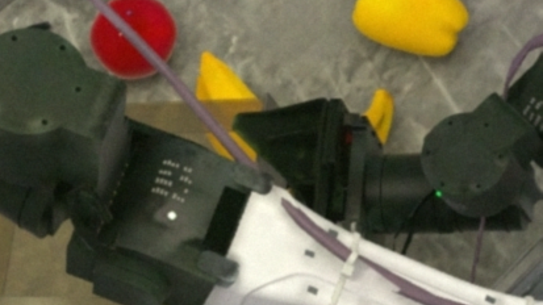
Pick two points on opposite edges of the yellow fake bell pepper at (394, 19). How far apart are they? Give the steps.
Actual size ≈ 9.4 cm
Endpoints: (353, 19), (468, 19)
Size in the image = 468 − 353 = 115 px
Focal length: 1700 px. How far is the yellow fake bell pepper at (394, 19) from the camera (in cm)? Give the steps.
Depth = focal length × actual size ÷ size in the image = 1700 × 9.4 ÷ 115 = 139.0 cm
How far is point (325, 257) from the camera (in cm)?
85.2
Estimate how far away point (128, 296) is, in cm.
86.1
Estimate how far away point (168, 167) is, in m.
0.857
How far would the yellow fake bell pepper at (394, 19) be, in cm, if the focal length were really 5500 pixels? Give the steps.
Depth = focal length × actual size ÷ size in the image = 5500 × 9.4 ÷ 115 = 449.6 cm
